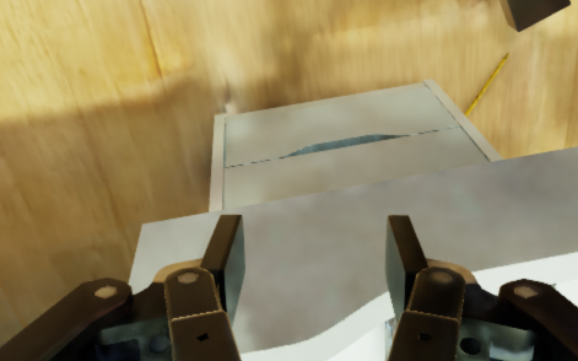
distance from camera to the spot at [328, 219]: 27.3 cm.
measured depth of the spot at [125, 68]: 84.3 cm.
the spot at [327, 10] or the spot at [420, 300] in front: The spot at [420, 300].
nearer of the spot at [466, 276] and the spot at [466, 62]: The spot at [466, 276].
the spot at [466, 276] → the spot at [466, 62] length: 81.1 cm.
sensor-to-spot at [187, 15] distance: 80.9 cm.
